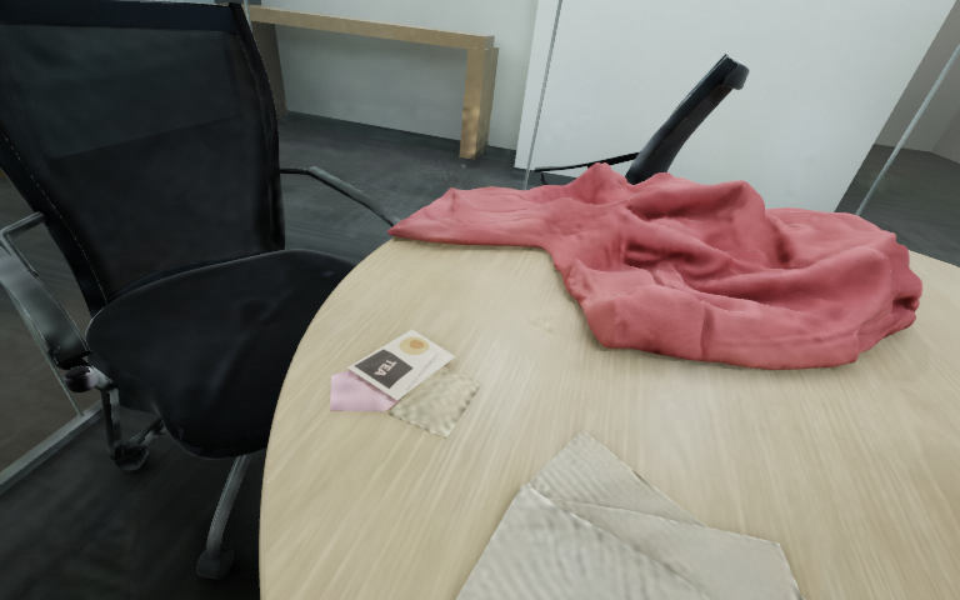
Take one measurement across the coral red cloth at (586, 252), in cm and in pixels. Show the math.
Physical span ≈ 54.3 cm
Edges: (392, 226), (919, 297)
Span in pixels = sqrt((919 - 392)^2 + (297 - 226)^2) = 532 px
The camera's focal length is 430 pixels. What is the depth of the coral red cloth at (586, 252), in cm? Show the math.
Distance from the camera = focal length * physical span / span in pixels = 430 * 54.3 / 532 = 43.9 cm
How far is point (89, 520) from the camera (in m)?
0.901
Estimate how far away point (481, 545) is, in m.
0.232
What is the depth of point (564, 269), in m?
0.472
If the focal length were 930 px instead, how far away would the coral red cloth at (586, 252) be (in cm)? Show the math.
Distance from the camera = focal length * physical span / span in pixels = 930 * 54.3 / 532 = 94.9 cm
